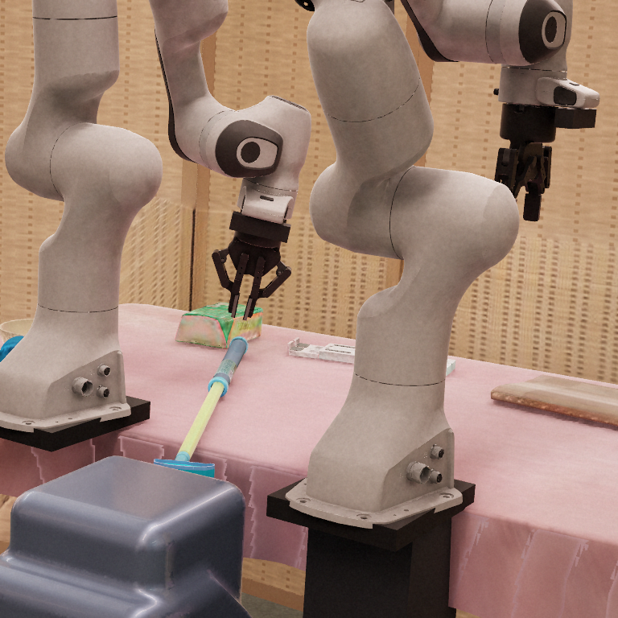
Camera-to-white folded laptop stand @ (333, 348) range? Roughly is fine. Tell me briefly.
Answer:
The depth is 8 ft.
Which is nearer in depth, pixel (429, 592) or pixel (301, 590)? Tell me briefly.
Answer:
Pixel (429, 592), I think.
i need the depth for pixel (251, 251)
Roughly is fine. Tell me briefly.
Answer:
Approximately 7 ft.
What distance separates the white folded laptop stand @ (333, 348) from pixel (597, 313)? Roughly is fine. Tell me briefly.
Answer:
roughly 2 ft
